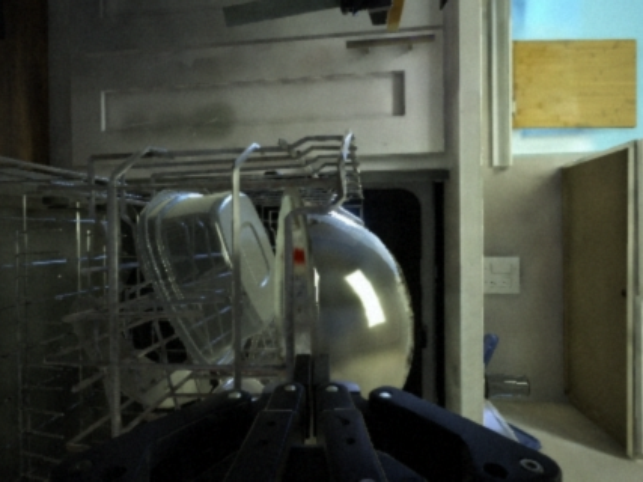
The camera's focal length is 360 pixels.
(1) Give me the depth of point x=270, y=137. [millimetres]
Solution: 676 mm.
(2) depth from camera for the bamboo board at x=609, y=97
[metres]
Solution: 1.237 m.
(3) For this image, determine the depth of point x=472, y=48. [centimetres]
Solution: 61.3 cm.
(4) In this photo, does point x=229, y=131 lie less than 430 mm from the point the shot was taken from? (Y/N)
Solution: N.
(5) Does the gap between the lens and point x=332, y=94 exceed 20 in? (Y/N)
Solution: Y.
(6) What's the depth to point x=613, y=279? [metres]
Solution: 0.978 m.
